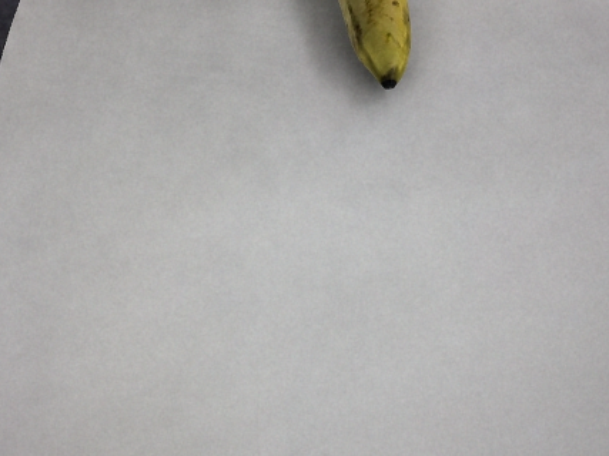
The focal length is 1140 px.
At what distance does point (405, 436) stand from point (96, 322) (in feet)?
0.54

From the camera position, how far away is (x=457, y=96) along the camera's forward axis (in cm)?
62.8

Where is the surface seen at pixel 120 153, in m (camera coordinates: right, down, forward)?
(-0.100, -0.041, 0.618)

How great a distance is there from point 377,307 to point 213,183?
0.370ft

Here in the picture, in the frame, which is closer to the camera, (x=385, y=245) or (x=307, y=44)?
(x=385, y=245)

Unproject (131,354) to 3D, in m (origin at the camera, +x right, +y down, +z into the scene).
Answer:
(-0.085, 0.062, 0.562)

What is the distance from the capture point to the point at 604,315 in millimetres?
563

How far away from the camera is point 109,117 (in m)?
0.63

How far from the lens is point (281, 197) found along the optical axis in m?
0.60

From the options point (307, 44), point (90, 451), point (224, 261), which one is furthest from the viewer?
point (307, 44)

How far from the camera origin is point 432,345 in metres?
0.56

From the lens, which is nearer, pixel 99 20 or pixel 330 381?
pixel 330 381

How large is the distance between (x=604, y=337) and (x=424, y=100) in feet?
0.54

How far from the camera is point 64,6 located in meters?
0.67

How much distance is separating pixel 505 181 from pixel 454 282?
6.7 centimetres

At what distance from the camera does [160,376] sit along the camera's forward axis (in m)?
0.56

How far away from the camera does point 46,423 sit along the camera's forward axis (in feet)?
1.79
